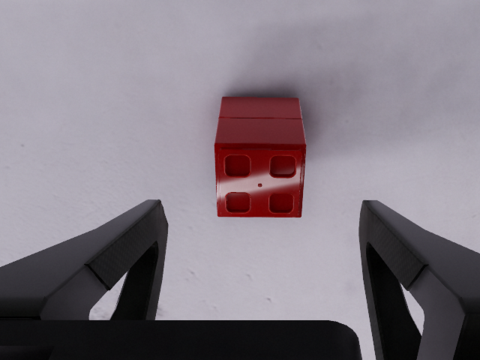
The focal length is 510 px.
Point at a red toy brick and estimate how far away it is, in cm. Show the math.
Position in the image: (243, 109)
Endpoints: (219, 107), (300, 108)
Apparent span = √((300 - 219)² + (108 - 107)²) = 81 px
Real span ≈ 3.1 cm
Distance from the camera = focal length · real span / apparent span = 510 · 3.1 / 81 = 19.5 cm
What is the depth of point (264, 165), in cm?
17.4
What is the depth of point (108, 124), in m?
0.209
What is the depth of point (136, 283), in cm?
14.3
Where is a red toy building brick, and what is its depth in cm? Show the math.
Position in the image: (260, 167)
Endpoints: (260, 118), (260, 217)
Apparent span = 217 - 118 = 99 px
Real span ≈ 3.6 cm
Distance from the camera = focal length · real span / apparent span = 510 · 3.6 / 99 = 18.5 cm
